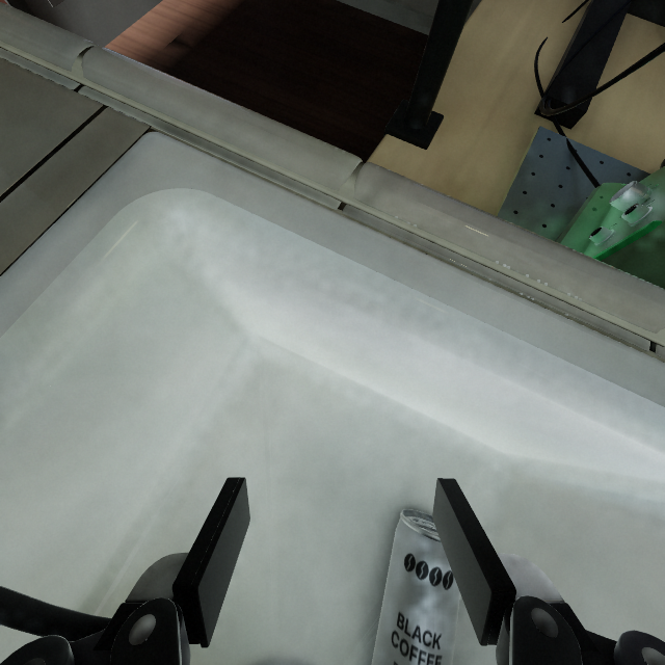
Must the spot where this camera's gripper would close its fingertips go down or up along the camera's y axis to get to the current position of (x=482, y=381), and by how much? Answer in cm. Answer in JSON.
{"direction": "up", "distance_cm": 3.9}

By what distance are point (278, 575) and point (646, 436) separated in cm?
29.4

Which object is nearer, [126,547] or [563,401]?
[563,401]

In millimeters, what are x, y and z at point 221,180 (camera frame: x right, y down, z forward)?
(-52, -71, 121)

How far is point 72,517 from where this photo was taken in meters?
0.16

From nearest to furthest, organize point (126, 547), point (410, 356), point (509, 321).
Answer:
point (509, 321) → point (410, 356) → point (126, 547)

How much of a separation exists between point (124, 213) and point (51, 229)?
1.15 inches

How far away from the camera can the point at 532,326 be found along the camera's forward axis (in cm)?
10.8

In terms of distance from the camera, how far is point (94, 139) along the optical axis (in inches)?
4.98

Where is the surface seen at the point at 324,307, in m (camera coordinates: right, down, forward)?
(-0.004, -0.013, 0.135)

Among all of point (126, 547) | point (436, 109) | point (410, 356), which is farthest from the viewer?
point (436, 109)

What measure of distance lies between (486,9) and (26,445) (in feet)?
2.83

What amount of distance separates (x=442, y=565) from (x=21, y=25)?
0.43 meters

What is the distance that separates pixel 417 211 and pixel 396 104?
72.49 inches

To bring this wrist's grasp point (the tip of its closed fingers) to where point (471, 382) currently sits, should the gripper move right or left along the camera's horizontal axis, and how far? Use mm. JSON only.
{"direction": "right", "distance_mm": 73}

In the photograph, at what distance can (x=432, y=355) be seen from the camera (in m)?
0.13

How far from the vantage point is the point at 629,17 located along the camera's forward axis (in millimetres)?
497

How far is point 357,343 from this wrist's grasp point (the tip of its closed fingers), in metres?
0.08

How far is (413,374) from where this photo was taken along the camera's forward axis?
0.566ft

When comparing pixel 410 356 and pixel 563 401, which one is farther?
pixel 410 356

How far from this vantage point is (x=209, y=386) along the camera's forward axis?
0.25 metres

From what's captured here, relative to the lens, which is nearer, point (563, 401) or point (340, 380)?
point (563, 401)

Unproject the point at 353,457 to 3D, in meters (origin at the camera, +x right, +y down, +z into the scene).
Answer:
(0.022, 0.131, 0.272)

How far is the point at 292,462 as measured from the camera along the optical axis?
10.57 inches

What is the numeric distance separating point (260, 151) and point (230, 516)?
15.3 cm

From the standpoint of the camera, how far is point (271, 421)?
27.7 cm

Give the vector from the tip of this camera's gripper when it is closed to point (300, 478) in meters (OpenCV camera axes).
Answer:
(-0.035, 0.085, 0.153)
